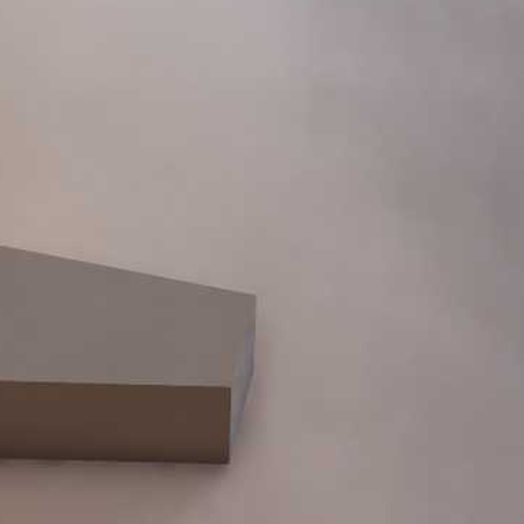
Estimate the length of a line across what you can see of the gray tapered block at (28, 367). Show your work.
Actual span ≈ 7.8 cm
Endpoints: (11, 459), (51, 255)
Apparent span = sqrt((51 - 11)^2 + (459 - 255)^2) = 208 px
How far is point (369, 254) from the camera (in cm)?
70.2
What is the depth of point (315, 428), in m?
0.620
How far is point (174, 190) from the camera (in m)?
0.729
